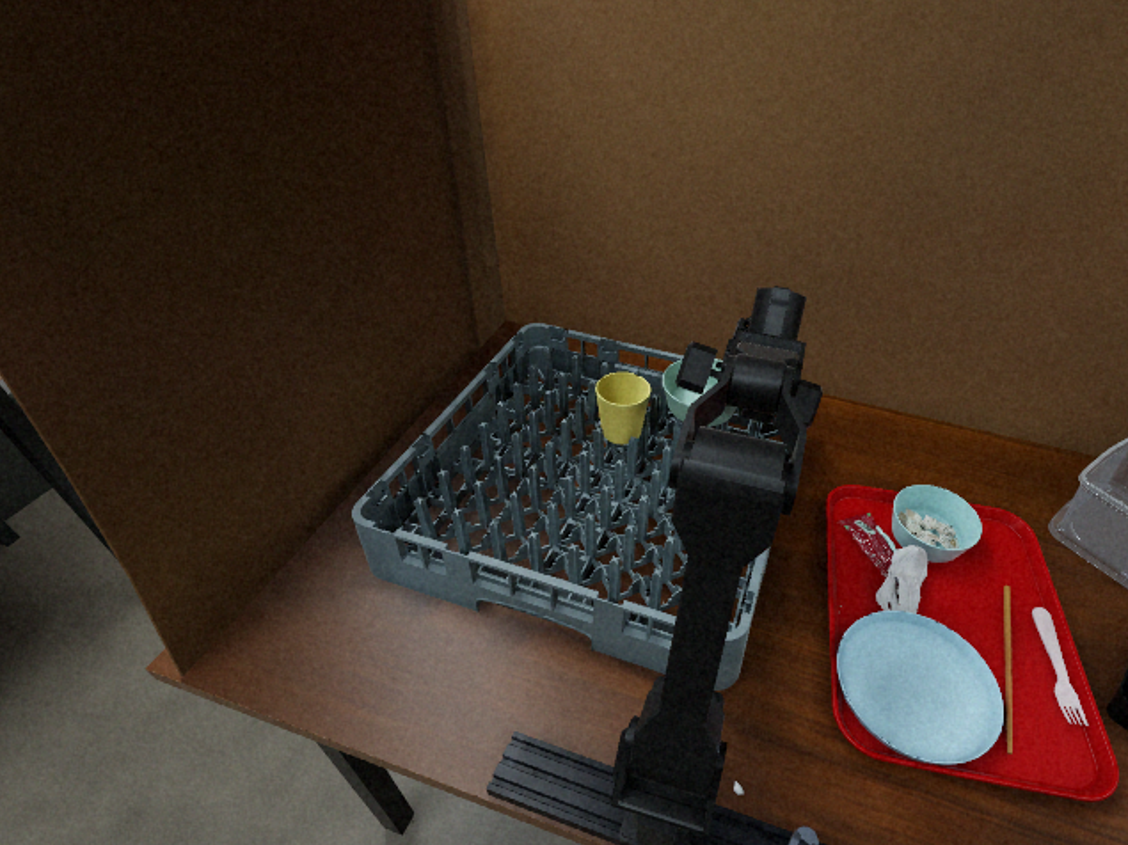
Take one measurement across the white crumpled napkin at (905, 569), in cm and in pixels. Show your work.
Real span ~ 9.0 cm
Endpoints: (894, 610), (912, 545)
Span in pixels = sqrt((912 - 894)**2 + (610 - 545)**2) = 67 px
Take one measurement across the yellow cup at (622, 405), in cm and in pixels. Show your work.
Real span ~ 10.4 cm
Endpoints: (622, 373), (622, 445)
Span in pixels = 445 - 373 = 72 px
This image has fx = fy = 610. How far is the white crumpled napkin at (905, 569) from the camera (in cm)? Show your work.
Depth = focal length * real span / span in pixels = 610 * 9.0 / 67 = 81.9 cm
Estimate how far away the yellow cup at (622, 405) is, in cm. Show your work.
Depth = focal length * real span / span in pixels = 610 * 10.4 / 72 = 88.1 cm
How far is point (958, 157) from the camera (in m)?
0.848
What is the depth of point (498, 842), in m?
1.247
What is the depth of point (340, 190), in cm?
75.1
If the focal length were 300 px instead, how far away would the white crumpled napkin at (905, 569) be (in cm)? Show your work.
Depth = focal length * real span / span in pixels = 300 * 9.0 / 67 = 40.3 cm
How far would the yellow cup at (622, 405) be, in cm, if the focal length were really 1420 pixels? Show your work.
Depth = focal length * real span / span in pixels = 1420 * 10.4 / 72 = 205.1 cm
